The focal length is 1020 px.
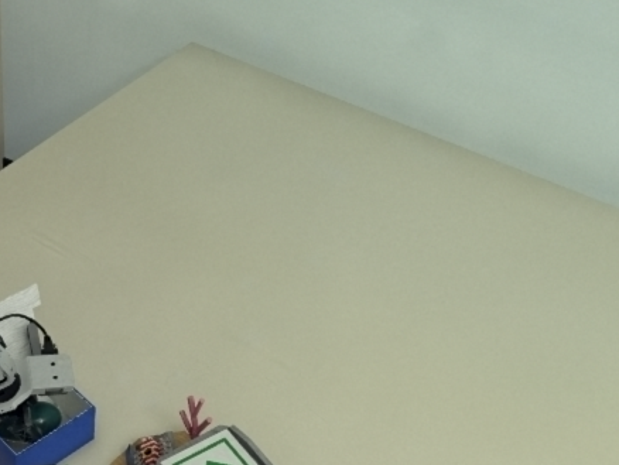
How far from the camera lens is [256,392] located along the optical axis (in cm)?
153.8

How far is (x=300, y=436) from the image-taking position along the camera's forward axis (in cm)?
148.8

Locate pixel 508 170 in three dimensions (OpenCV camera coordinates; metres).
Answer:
(0.405, -0.127, 2.119)

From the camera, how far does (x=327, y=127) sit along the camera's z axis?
2131 mm

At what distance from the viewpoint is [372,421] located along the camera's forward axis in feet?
5.03

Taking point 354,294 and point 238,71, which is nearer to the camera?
point 354,294

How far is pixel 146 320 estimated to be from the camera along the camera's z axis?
1615 mm

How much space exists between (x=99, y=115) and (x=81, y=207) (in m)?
0.30

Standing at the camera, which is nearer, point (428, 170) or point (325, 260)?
point (325, 260)

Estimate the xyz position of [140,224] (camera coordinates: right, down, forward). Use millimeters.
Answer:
(-299, -15, 1794)

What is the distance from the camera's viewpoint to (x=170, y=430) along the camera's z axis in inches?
57.25

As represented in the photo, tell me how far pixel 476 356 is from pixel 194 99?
2.744ft

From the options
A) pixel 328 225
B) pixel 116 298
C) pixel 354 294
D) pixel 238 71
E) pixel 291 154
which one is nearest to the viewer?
pixel 116 298

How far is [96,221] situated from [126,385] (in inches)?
15.11

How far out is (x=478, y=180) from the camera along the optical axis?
207.4cm

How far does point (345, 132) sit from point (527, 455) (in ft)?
2.76

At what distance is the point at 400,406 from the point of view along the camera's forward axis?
156.7cm

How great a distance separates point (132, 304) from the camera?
163.6 cm

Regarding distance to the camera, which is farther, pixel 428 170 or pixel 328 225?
pixel 428 170

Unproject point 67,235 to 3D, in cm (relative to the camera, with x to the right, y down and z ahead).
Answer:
(-41.7, 0.5, 173.8)

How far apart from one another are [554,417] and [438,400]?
0.598 feet

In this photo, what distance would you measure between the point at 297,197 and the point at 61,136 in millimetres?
473

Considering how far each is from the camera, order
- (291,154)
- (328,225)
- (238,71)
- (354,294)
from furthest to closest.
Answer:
1. (238,71)
2. (291,154)
3. (328,225)
4. (354,294)
